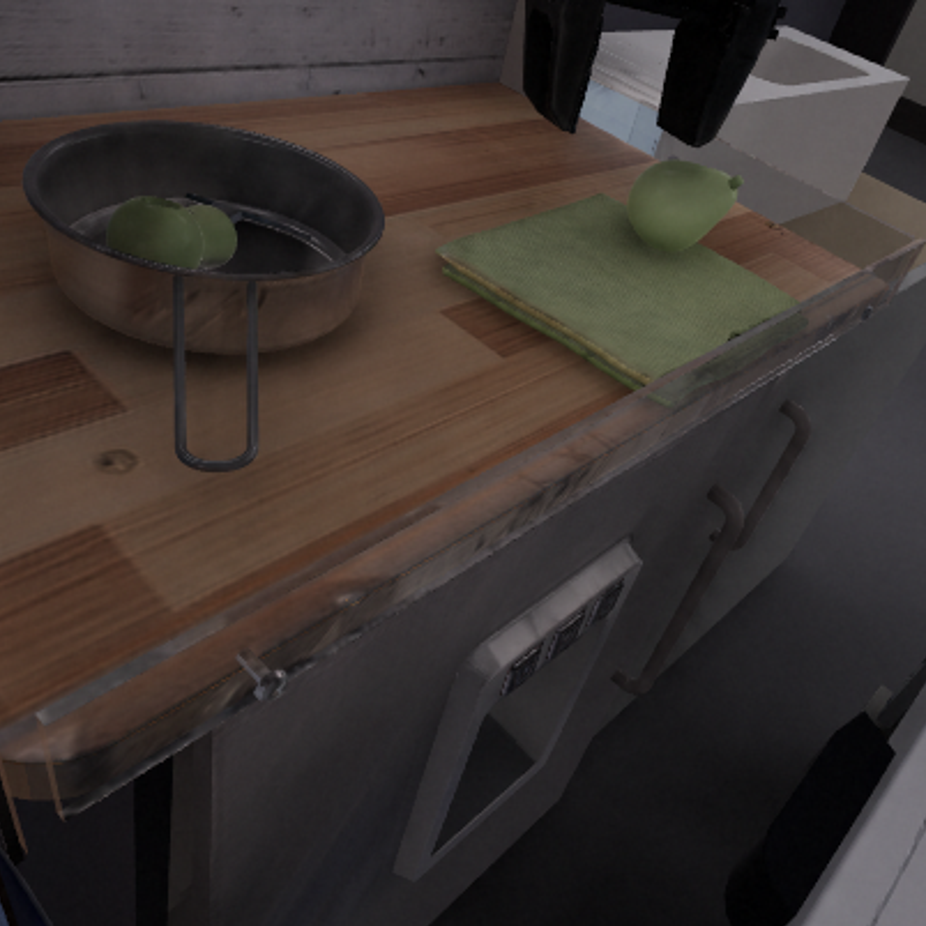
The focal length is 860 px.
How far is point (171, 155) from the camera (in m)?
0.28
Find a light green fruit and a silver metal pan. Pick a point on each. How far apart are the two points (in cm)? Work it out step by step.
Light green fruit: pixel (662, 219), depth ≈ 33.1 cm
Silver metal pan: pixel (307, 289), depth ≈ 23.6 cm
Gap across the image ≈ 12.5 cm
Depth gap = 33.1 - 23.6 = 9.5 cm
Total distance = √(gap across the image² + depth gap²) = √(12.5² + 9.5²) = 15.7 cm
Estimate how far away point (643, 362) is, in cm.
28.2
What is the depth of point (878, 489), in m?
1.25
